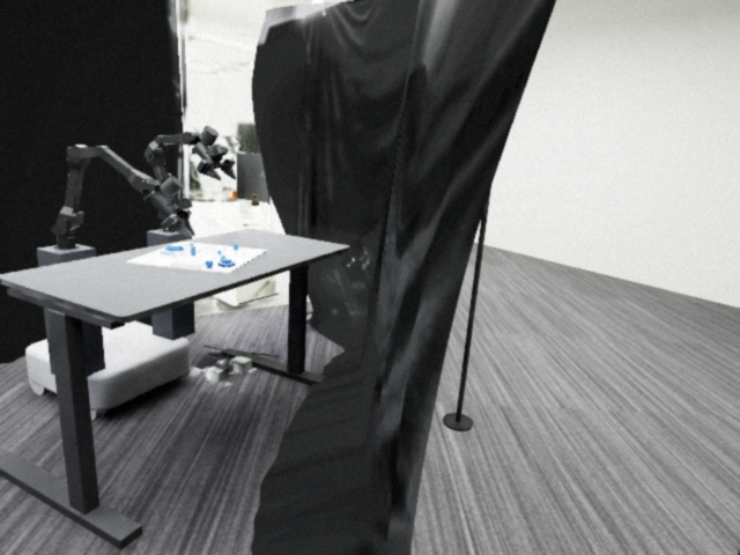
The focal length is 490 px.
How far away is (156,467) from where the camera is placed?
71.77 inches

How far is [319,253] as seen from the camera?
2083mm

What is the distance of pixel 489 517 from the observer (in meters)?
1.69

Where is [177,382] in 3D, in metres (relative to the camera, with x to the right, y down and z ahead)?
(-0.960, 0.522, 2.447)

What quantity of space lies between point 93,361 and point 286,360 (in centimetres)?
101.5

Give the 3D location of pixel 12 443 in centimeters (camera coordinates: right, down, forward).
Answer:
(-138.7, 64.3, 190.3)

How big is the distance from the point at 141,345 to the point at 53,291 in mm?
965

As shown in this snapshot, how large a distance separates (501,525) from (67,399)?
56.33 inches

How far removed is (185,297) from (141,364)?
928 millimetres

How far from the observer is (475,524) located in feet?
5.43

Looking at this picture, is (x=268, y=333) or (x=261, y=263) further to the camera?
(x=268, y=333)

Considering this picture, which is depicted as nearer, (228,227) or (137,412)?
(137,412)

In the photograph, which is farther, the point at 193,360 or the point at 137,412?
the point at 193,360

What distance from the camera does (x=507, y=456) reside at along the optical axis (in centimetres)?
203.6

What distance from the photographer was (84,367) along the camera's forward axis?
4.731ft

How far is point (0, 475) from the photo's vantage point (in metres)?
1.72

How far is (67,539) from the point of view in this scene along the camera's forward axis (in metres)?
1.48
